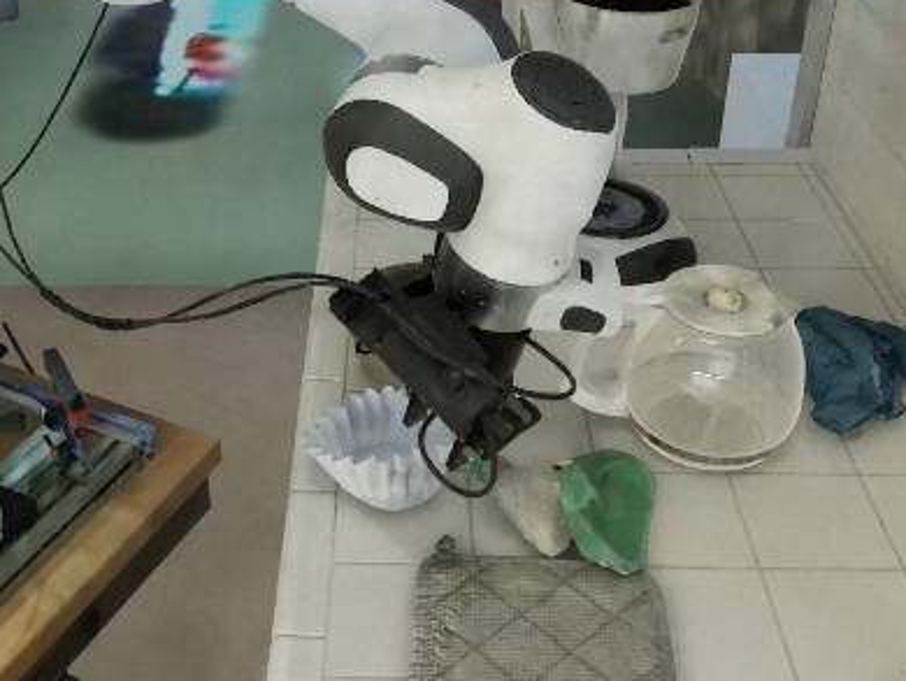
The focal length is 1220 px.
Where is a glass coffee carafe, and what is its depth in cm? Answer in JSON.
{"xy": [698, 377], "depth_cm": 99.8}
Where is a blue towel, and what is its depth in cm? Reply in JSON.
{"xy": [839, 347], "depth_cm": 114.8}
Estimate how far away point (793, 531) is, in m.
0.989
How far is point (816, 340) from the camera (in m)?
1.143
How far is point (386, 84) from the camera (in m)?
0.756
